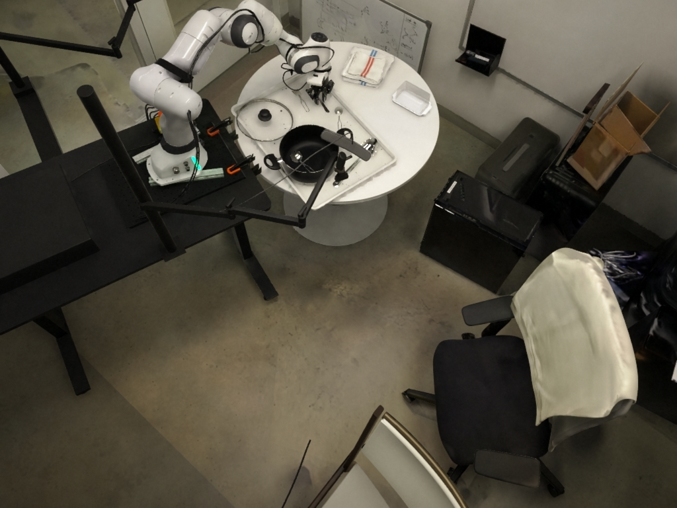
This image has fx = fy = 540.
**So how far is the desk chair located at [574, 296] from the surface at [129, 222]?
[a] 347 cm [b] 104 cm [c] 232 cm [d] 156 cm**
d

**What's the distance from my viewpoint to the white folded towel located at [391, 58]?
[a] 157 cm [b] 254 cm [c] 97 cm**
b

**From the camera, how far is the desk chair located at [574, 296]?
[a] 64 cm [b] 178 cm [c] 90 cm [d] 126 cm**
b

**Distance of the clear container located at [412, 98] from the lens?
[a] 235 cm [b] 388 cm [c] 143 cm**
a

